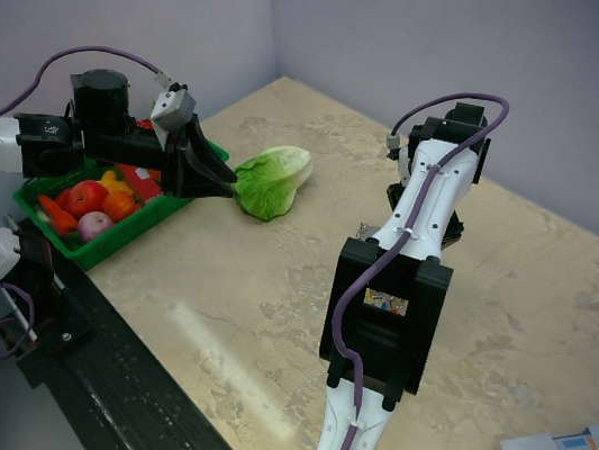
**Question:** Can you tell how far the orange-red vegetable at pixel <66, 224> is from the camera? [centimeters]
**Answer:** approximately 92.1 cm

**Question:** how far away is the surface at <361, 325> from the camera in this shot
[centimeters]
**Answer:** approximately 44.4 cm

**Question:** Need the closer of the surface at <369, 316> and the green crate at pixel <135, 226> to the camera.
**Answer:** the surface at <369, 316>

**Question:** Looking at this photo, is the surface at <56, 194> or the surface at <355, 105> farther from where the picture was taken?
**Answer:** the surface at <355, 105>

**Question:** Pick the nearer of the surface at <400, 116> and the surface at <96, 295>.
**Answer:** the surface at <96, 295>

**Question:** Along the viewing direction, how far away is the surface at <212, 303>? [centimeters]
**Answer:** approximately 86.3 cm

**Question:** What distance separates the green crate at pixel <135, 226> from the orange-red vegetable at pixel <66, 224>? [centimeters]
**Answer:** approximately 12.2 cm

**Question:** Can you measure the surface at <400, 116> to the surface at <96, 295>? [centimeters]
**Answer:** approximately 72.9 cm

